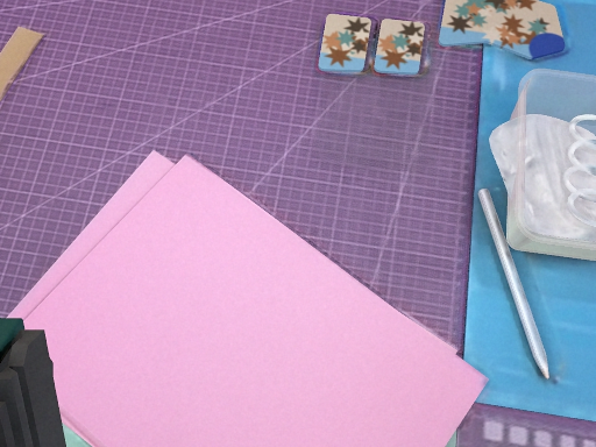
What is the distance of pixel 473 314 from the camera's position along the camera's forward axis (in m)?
0.534

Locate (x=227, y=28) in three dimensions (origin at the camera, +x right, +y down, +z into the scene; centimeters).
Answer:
(-6.5, -17.9, 62.9)

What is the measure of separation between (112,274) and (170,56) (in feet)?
0.684

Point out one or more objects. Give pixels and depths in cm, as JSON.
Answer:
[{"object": "silver pen", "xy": [517, 291], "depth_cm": 53.0}, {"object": "small rounded rectangular tile", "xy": [396, 36], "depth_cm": 62.4}, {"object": "long narrow cardboard strip", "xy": [25, 41], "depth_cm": 61.5}]

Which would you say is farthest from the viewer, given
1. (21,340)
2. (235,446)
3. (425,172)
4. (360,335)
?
(425,172)

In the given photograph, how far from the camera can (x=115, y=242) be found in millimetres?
545

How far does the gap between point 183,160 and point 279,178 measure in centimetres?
8.3

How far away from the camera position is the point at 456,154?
23.10 inches

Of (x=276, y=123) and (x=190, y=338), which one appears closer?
(x=190, y=338)

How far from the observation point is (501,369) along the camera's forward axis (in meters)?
0.519

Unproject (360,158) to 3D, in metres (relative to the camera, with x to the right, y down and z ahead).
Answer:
(0.053, -0.055, 0.582)

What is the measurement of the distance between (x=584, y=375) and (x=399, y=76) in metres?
0.294

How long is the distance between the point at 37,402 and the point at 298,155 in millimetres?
499

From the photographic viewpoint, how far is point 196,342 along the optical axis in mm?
517

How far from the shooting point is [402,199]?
0.569m

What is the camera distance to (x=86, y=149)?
57.8 centimetres

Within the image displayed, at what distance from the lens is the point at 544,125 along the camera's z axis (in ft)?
1.805

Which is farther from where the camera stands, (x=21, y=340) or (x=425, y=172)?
(x=425, y=172)
